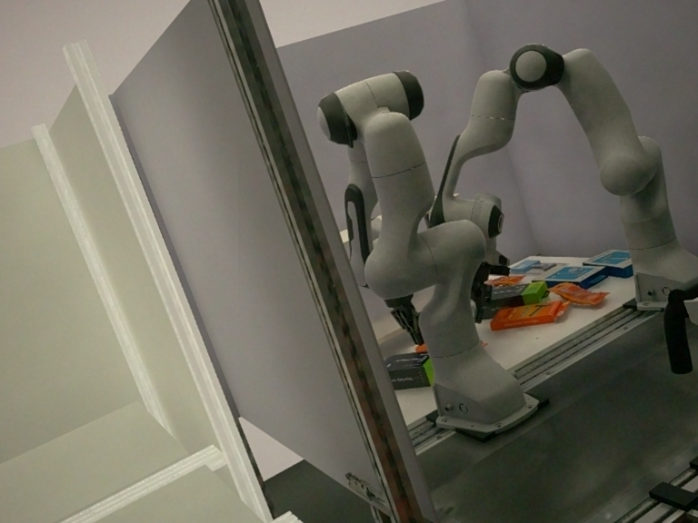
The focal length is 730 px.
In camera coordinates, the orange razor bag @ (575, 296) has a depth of 2.0 m.
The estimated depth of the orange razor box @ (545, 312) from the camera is 1.9 m.
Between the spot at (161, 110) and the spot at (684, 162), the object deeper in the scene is the spot at (684, 162).
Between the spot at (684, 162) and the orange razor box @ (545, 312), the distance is 0.6 m.
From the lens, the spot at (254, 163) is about 1.3 m away.
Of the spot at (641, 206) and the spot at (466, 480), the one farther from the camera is the spot at (641, 206).
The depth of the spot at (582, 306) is 1.9 m.
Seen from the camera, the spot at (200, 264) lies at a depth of 1.9 m.
